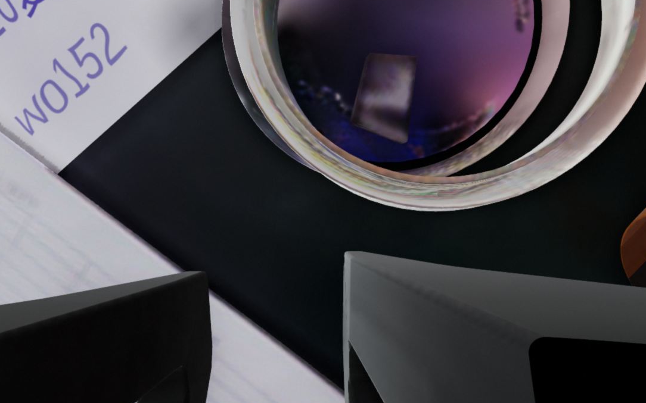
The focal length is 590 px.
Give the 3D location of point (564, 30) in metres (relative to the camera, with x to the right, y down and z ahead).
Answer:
(0.057, -0.041, 0.140)

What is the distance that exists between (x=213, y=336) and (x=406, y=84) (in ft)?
0.268

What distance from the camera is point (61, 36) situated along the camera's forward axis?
0.536 feet

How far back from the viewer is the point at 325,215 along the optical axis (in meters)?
0.155

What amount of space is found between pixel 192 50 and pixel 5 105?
0.182 ft

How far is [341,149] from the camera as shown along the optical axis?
0.123 m

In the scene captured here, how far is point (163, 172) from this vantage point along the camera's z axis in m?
0.161

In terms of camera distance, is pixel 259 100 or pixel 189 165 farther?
pixel 189 165

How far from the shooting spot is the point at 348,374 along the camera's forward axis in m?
0.069

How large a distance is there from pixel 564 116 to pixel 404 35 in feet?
0.148

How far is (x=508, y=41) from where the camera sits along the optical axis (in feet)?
0.489

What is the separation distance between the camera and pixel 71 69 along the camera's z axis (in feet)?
0.534

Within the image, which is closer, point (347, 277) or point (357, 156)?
point (347, 277)

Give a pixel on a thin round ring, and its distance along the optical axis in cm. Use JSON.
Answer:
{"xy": [553, 37], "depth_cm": 14.4}

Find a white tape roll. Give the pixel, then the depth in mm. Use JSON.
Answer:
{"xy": [645, 8], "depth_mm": 124}

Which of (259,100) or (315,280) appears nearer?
(259,100)

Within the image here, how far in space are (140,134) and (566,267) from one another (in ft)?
0.385

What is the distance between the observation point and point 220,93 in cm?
16.0

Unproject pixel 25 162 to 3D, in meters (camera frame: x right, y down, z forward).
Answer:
(-0.082, -0.011, 0.162)
